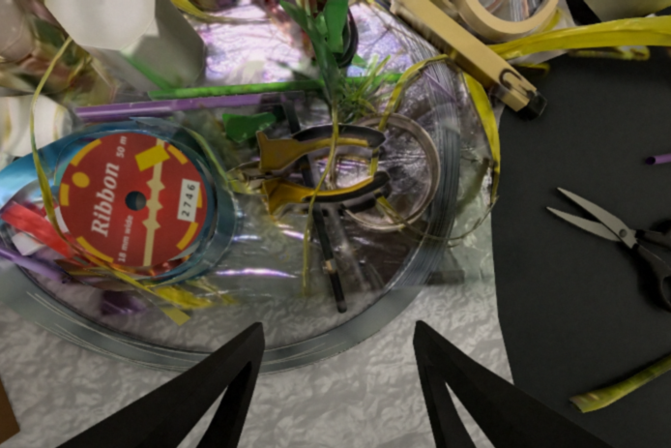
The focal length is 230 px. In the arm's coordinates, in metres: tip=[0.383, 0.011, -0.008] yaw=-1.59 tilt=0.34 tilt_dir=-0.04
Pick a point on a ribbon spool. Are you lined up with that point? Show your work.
Ribbon spool: at (147, 179)
Going straight down, the gripper lands at: (341, 286)
Error right in the picture ≈ -0.116 m
Error up in the picture ≈ 0.073 m
Picture right, in the arm's axes = (cos(yaw), sin(yaw)) = (cos(-1.59), sin(-1.59)) = (-0.019, -1.000)
Picture up, in the arm's axes = (-sin(yaw), cos(yaw)) = (1.000, -0.019)
Move = error right × picture right + error up × picture up = -0.116 × (-0.019, -1.000) + 0.073 × (1.000, -0.019) = (0.075, 0.115) m
New position = tip + move = (0.383, 0.011) + (0.075, 0.115) = (0.458, 0.126) m
Length of the move = √(0.075² + 0.115²) = 0.137 m
Lined up (within 0.02 m)? 0.137 ≥ 0.02, so no
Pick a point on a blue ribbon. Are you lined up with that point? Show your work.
Blue ribbon: at (65, 153)
Going straight down, the gripper lands at: (341, 286)
Error right in the picture ≈ -0.167 m
Error up in the picture ≈ 0.088 m
Picture right, in the arm's axes = (cos(yaw), sin(yaw)) = (cos(-1.59), sin(-1.59)) = (-0.019, -1.000)
Picture up, in the arm's axes = (-sin(yaw), cos(yaw)) = (1.000, -0.019)
Move = error right × picture right + error up × picture up = -0.167 × (-0.019, -1.000) + 0.088 × (1.000, -0.019) = (0.091, 0.165) m
New position = tip + move = (0.383, 0.011) + (0.091, 0.165) = (0.474, 0.176) m
Length of the move = √(0.091² + 0.165²) = 0.188 m
Lined up (within 0.02 m)? 0.188 ≥ 0.02, so no
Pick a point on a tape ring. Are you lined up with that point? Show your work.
Tape ring: at (368, 120)
Going straight down, the gripper lands at: (341, 286)
Error right in the picture ≈ 0.019 m
Error up in the picture ≈ 0.125 m
Picture right, in the arm's axes = (cos(yaw), sin(yaw)) = (cos(-1.59), sin(-1.59)) = (-0.019, -1.000)
Picture up, in the arm's axes = (-sin(yaw), cos(yaw)) = (1.000, -0.019)
Move = error right × picture right + error up × picture up = 0.019 × (-0.019, -1.000) + 0.125 × (1.000, -0.019) = (0.125, -0.021) m
New position = tip + move = (0.383, 0.011) + (0.125, -0.021) = (0.508, -0.010) m
Length of the move = √(0.125² + (-0.021)²) = 0.127 m
Lined up (within 0.02 m)? 0.127 ≥ 0.02, so no
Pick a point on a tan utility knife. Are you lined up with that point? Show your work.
Tan utility knife: at (463, 49)
Going straight down, the gripper lands at: (341, 286)
Error right in the picture ≈ 0.087 m
Error up in the picture ≈ 0.178 m
Picture right, in the arm's axes = (cos(yaw), sin(yaw)) = (cos(-1.59), sin(-1.59)) = (-0.019, -1.000)
Picture up, in the arm's axes = (-sin(yaw), cos(yaw)) = (1.000, -0.019)
Move = error right × picture right + error up × picture up = 0.087 × (-0.019, -1.000) + 0.178 × (1.000, -0.019) = (0.176, -0.090) m
New position = tip + move = (0.383, 0.011) + (0.176, -0.090) = (0.559, -0.079) m
Length of the move = √(0.176² + (-0.090)²) = 0.198 m
Lined up (within 0.02 m)? 0.198 ≥ 0.02, so no
